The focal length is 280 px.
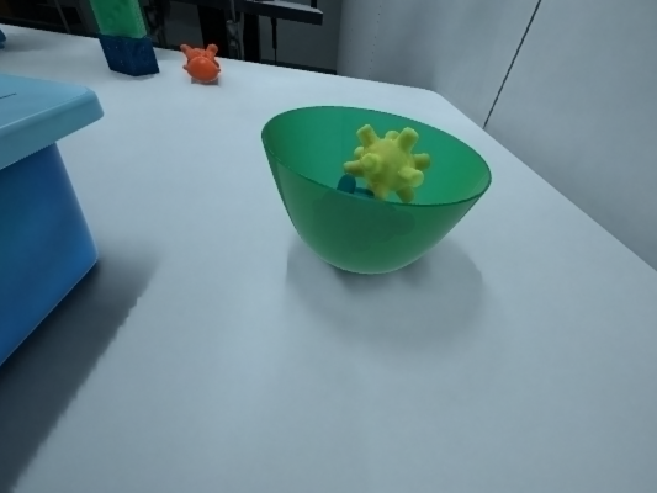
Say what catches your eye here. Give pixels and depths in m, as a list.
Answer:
- navy blue block [123, 49]: 0.491 m
- yellow knobby toy ball [387, 174]: 0.205 m
- orange toy [206, 70]: 0.523 m

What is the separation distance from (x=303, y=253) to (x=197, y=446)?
0.131 m

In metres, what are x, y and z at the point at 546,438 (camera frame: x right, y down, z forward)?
(0.114, 0.099, 0.132)

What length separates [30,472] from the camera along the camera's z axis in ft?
0.386

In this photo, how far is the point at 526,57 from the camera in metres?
0.428

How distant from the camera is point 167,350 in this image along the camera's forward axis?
0.513 feet

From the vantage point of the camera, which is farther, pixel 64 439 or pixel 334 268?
pixel 334 268

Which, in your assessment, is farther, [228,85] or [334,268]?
[228,85]

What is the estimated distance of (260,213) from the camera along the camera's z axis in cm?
25.4

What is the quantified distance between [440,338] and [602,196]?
30.9cm

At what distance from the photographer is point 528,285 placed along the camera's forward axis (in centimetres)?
21.4

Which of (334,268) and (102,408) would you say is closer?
(102,408)

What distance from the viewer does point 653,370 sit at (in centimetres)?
16.4

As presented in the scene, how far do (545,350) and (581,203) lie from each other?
269mm

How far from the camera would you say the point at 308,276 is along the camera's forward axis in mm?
203

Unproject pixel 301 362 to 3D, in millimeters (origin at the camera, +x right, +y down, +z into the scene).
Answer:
(-14, 65, 155)

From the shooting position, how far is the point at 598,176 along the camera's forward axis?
305 millimetres

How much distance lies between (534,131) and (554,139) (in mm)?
46
